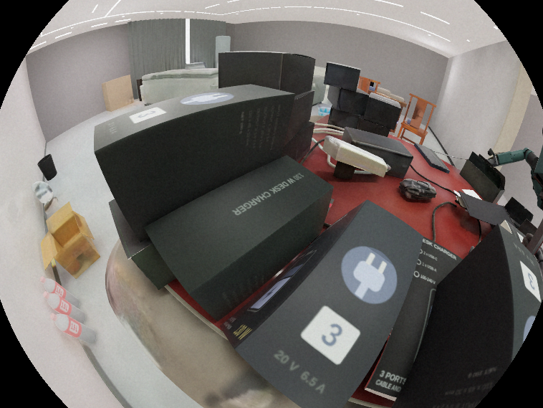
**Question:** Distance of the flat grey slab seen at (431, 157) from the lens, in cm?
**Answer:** 53.0 centimeters

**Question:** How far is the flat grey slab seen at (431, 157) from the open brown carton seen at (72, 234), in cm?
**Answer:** 209.0 centimeters

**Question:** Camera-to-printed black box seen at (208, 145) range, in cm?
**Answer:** 14.6 centimeters

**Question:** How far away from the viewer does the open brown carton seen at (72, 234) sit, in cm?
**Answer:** 91.0 centimeters

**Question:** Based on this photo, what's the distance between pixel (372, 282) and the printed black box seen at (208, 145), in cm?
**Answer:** 15.9 centimeters

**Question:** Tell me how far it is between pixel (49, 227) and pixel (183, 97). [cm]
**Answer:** 156.9 centimeters

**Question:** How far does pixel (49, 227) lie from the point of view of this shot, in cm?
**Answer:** 73.0 centimeters

